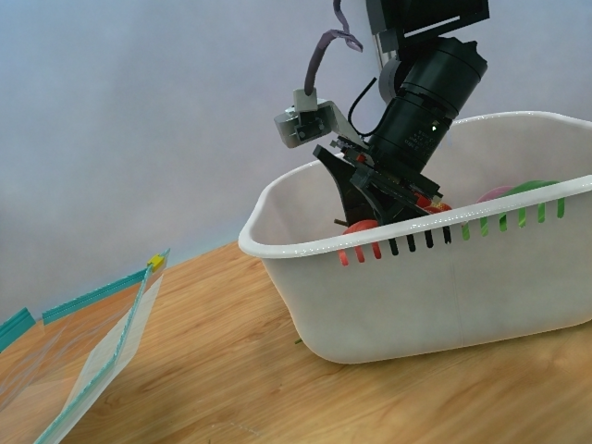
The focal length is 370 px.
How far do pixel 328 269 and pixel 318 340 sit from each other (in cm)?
8.9

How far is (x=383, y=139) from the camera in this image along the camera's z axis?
326 millimetres

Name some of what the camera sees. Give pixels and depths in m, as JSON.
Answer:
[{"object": "translucent bag", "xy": [52, 405], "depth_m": 0.378}]

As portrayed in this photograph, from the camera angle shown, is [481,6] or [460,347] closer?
[481,6]

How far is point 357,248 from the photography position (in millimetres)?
361

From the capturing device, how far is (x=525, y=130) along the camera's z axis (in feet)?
1.459

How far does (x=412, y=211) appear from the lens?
0.314 metres

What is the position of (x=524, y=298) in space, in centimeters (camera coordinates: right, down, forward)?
(18.2, 6.1, 29.8)

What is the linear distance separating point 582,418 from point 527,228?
0.133 m

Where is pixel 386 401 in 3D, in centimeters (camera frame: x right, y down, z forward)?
(7.5, 15.1, 31.2)

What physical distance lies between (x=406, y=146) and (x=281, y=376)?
252 mm

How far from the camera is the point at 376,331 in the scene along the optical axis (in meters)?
0.323

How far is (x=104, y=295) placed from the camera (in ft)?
0.884

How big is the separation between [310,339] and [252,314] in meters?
0.160

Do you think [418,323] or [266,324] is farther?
[266,324]

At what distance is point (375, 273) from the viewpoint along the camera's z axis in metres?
0.291

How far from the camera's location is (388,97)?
0.397 metres

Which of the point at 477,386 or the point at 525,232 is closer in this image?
the point at 525,232
